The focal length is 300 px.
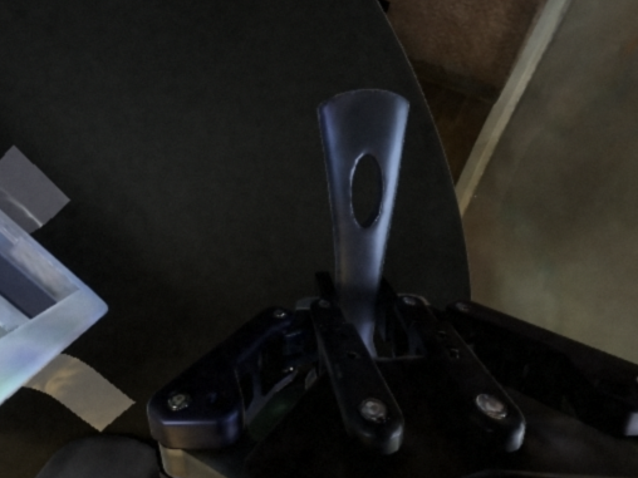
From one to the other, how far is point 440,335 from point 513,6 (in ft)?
3.735

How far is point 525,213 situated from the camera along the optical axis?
0.723 m

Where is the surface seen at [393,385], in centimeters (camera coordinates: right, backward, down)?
(1.9, -8.1, 3.9)

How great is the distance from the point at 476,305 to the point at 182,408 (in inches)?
4.20

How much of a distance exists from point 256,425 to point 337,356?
0.542 feet

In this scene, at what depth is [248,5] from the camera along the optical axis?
0.181 meters

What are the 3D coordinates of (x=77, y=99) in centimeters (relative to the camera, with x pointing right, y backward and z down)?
(-15.9, -18.4, -9.0)

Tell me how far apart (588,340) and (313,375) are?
0.557 metres

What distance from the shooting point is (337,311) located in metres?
0.113

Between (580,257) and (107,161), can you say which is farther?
(580,257)

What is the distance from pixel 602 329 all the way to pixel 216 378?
0.641m

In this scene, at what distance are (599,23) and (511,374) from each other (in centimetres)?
95.2

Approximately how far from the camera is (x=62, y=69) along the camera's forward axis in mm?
179

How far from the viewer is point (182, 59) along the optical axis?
0.605ft

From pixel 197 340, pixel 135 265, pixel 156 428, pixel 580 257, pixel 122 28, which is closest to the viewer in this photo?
pixel 156 428

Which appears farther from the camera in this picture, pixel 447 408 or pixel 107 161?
pixel 107 161

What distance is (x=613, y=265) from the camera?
1.713 feet

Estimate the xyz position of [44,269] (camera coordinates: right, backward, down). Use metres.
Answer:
(-0.204, -0.205, 0.023)

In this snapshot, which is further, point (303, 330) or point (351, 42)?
point (351, 42)

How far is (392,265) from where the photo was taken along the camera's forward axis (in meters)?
0.234

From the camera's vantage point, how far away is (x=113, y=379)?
240 mm

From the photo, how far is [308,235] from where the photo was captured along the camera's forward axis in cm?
22.2

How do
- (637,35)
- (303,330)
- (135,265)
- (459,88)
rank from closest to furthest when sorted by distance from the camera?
(303,330), (135,265), (637,35), (459,88)
